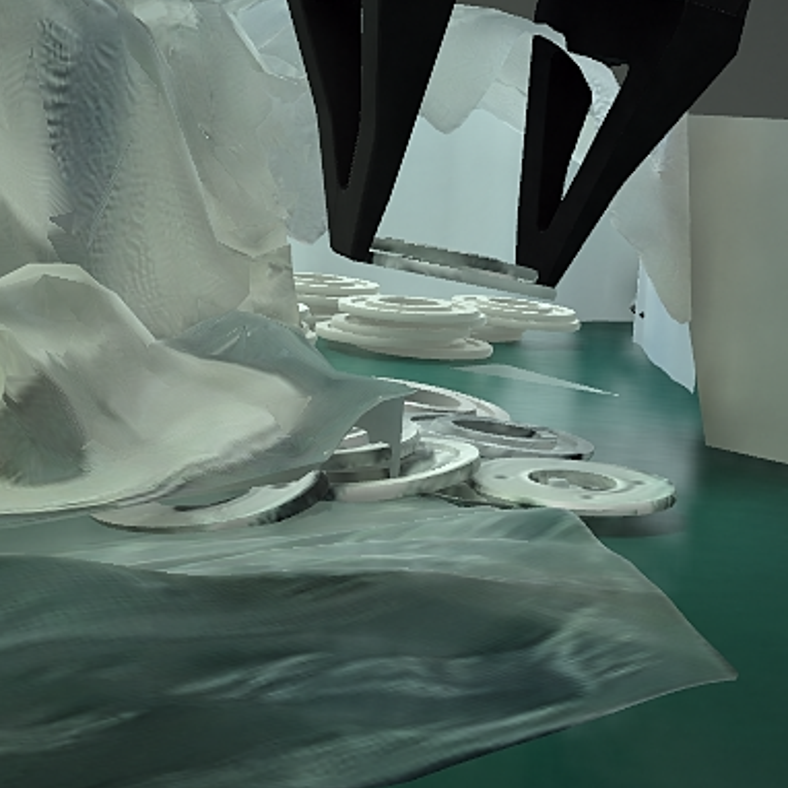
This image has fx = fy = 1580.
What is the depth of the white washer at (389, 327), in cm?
54.6
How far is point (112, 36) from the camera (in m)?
0.34
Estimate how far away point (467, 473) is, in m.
0.33
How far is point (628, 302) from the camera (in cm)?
70.2
